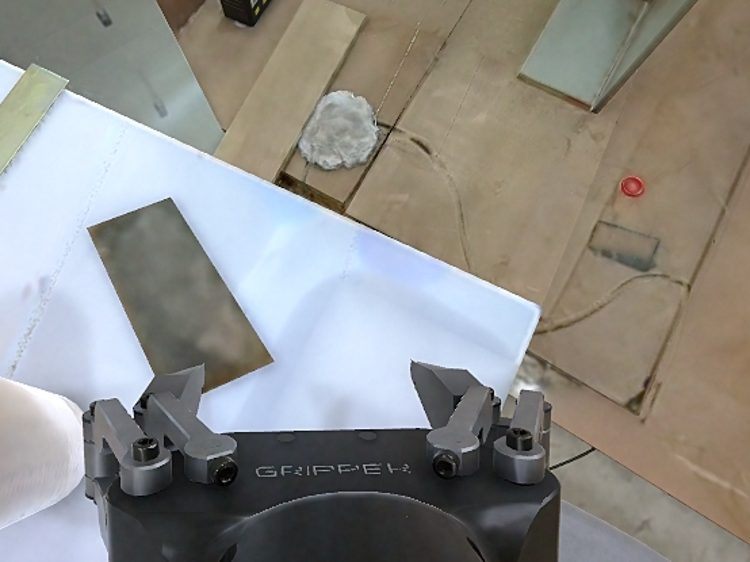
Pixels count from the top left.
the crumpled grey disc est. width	0.157 m
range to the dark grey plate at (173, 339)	0.295 m
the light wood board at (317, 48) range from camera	1.218 m
